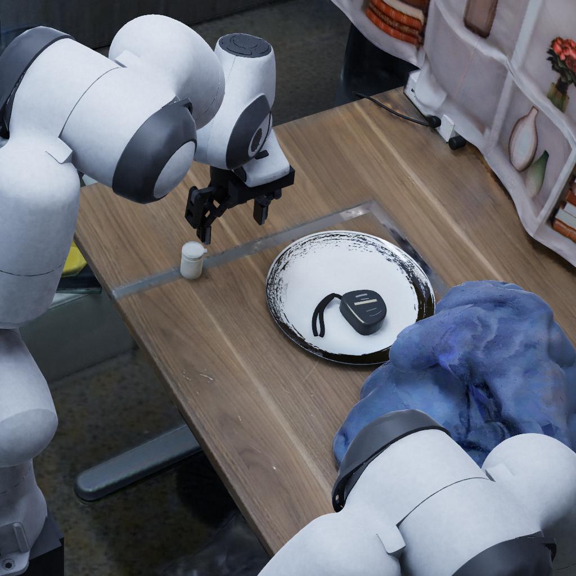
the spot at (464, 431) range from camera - 1.8 m
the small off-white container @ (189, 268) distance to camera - 2.0 m
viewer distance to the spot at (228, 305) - 2.0 m
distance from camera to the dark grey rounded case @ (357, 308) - 2.0 m
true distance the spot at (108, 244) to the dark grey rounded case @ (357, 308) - 0.4 m
